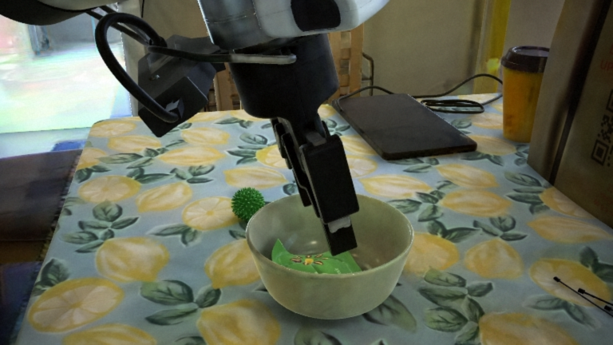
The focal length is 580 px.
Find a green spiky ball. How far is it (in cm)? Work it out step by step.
Position in the image: (246, 204)
Opposite edges: (234, 213), (258, 191)
Size in pixels = √((258 − 234)² + (213 − 191)²) = 33 px
Physical size ≈ 3.7 cm
Distance = focal length × physical size / size in pixels = 580 × 3.7 / 33 = 65.0 cm
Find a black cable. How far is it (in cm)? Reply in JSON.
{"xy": [472, 103], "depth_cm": 97.6}
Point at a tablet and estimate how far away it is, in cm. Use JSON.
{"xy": [394, 122], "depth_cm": 90.8}
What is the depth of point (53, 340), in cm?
47.3
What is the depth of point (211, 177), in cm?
75.7
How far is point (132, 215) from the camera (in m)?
0.67
